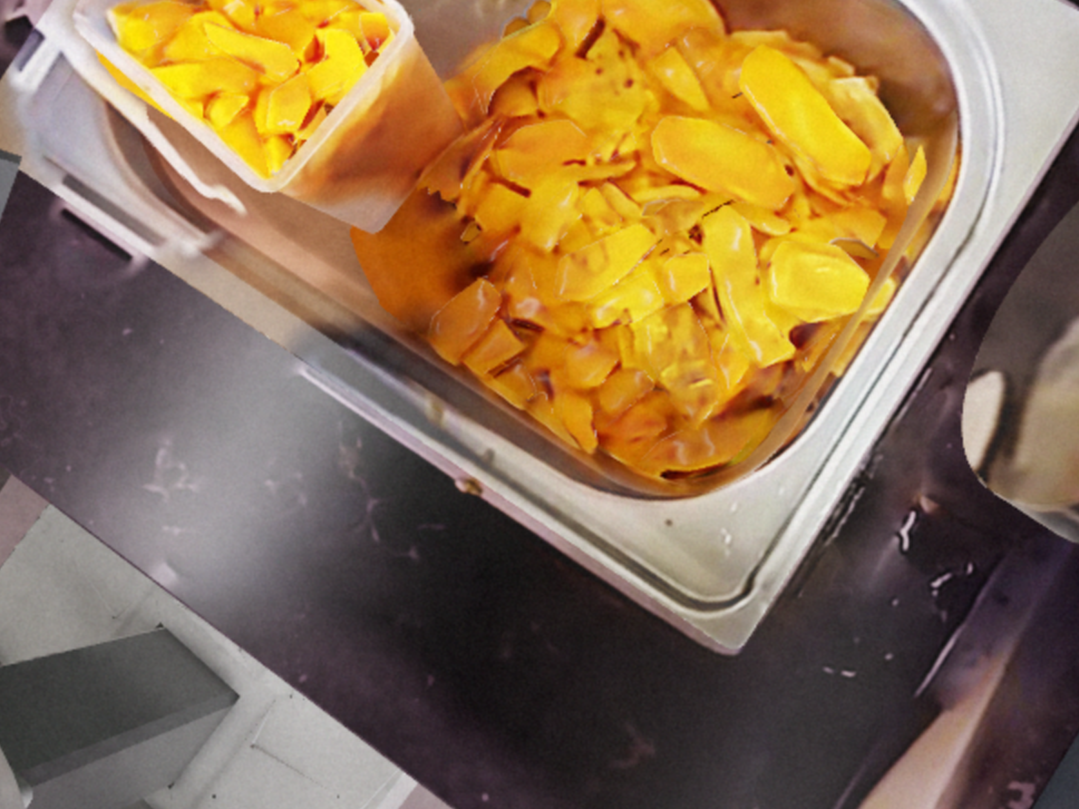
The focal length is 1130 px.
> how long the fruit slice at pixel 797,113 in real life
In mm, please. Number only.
103
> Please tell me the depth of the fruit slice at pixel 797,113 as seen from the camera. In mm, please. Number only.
676
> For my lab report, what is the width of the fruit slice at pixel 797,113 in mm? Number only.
36
